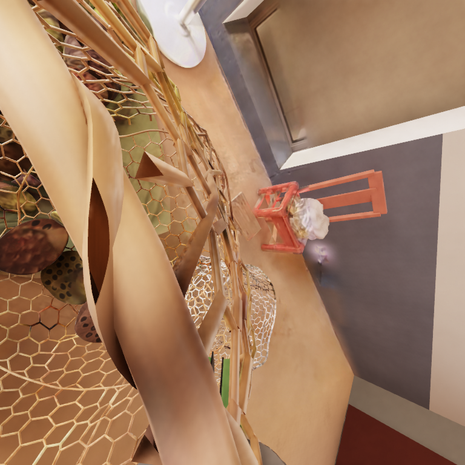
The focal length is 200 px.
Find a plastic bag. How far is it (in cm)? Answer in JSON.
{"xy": [306, 216], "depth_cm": 117.0}
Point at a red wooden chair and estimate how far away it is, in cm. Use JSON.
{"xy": [296, 244], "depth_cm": 132.0}
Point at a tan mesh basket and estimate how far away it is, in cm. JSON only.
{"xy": [143, 323], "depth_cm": 1.6}
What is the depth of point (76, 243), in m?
0.016
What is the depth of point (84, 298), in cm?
41.6
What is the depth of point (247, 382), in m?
0.067
